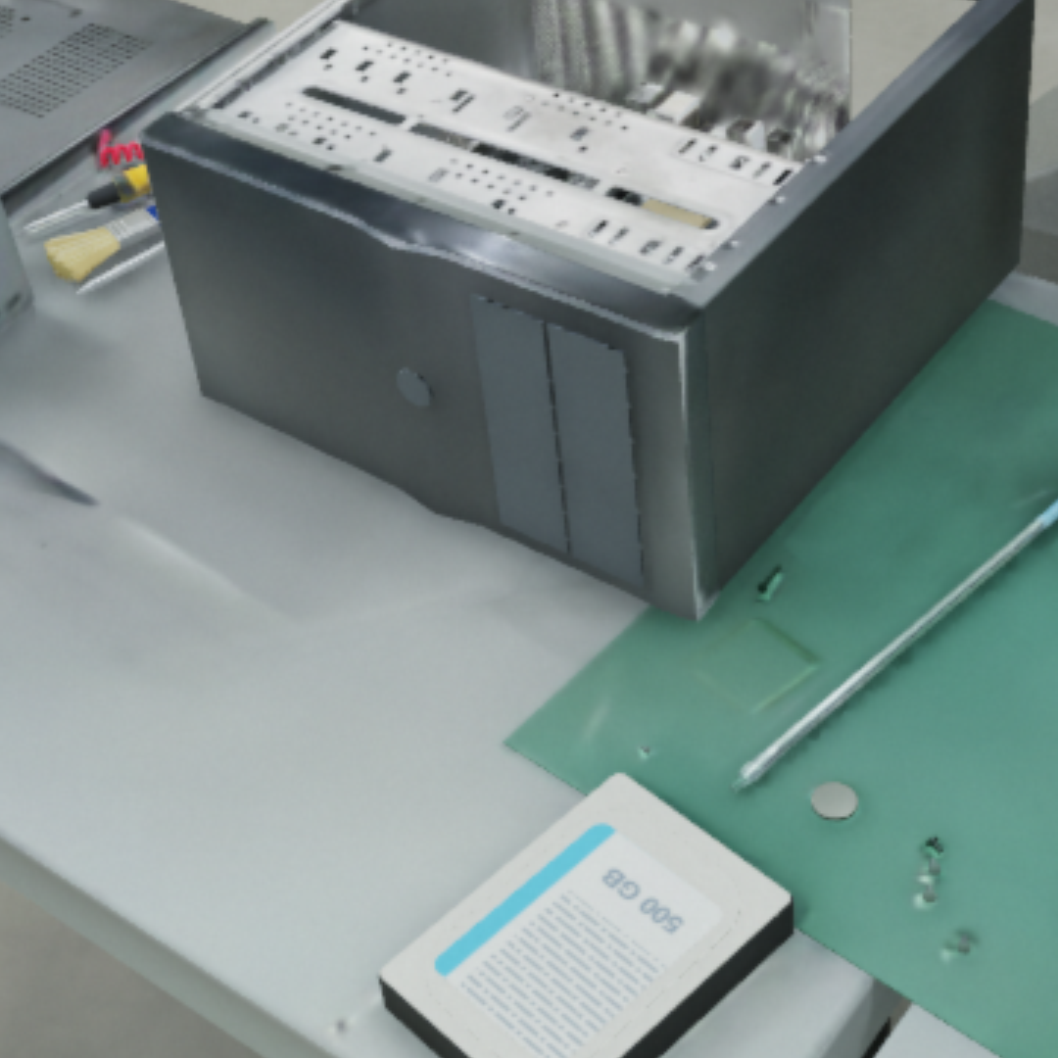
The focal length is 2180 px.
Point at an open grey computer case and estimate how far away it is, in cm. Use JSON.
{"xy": [304, 292], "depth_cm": 111.7}
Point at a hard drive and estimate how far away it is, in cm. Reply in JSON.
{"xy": [627, 880], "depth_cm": 91.6}
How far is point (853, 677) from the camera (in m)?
1.00
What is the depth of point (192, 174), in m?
1.13
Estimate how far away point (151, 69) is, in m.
1.52
